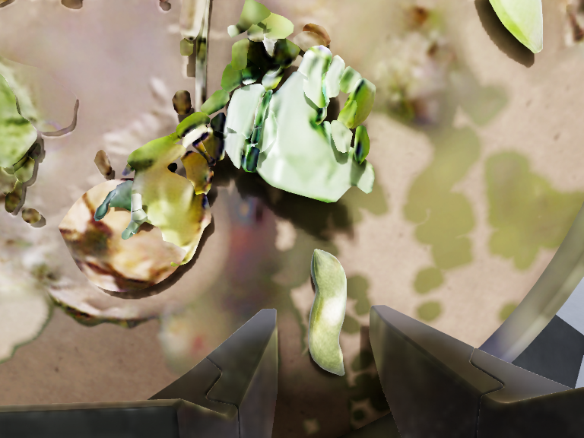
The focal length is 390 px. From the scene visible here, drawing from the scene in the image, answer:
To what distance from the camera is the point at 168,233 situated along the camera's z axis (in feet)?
0.35

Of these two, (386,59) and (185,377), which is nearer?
(185,377)

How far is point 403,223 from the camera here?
0.11 meters

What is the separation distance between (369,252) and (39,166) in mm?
98

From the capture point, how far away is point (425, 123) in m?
0.11

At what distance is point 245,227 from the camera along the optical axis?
11.4 cm

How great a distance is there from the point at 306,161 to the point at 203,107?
3.0 centimetres

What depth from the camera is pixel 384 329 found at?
0.09 meters

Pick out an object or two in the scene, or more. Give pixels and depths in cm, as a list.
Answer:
- green leaves (311, 153): 9.6 cm
- green pod (332, 306): 11.1 cm
- brown leaf (105, 259): 10.6 cm

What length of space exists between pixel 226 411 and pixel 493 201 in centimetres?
9.5

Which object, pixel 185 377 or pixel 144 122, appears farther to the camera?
pixel 144 122

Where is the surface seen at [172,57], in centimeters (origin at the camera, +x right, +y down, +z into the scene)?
(-3.2, -4.3, 10.2)

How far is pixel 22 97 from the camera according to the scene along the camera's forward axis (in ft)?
0.34

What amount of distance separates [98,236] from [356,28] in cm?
8.8

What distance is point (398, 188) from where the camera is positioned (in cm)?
11.1

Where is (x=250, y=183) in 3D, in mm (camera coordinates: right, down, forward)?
(-12, -10, 110)

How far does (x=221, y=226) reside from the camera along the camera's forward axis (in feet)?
0.37
